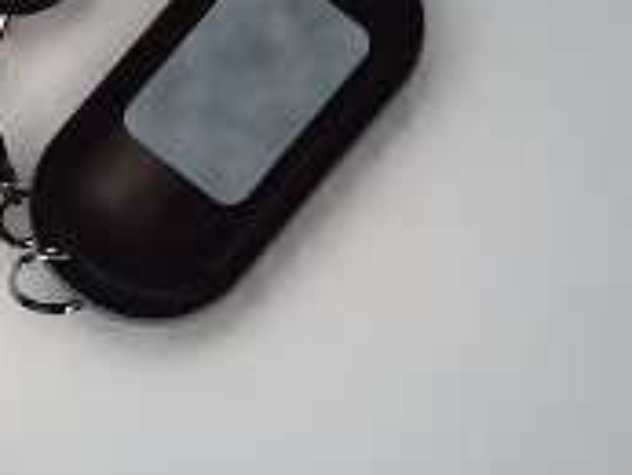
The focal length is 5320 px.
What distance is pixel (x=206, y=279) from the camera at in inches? 31.5in
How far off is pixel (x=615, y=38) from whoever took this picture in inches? 32.5in
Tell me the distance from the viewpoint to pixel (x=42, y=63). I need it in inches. 32.3in
